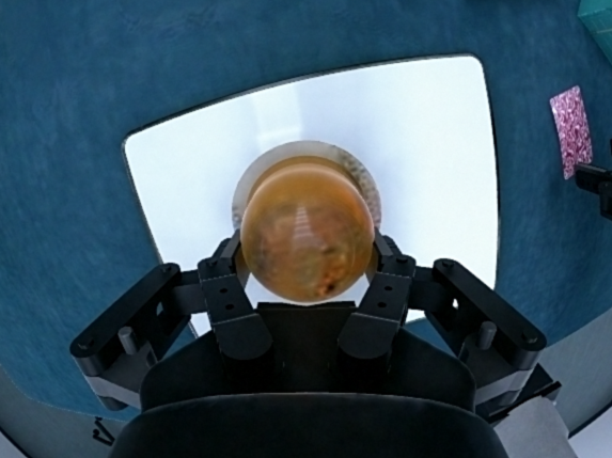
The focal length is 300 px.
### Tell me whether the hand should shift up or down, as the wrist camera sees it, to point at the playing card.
up

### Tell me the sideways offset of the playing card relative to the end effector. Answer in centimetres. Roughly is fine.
right: 26

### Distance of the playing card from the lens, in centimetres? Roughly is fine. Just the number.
20

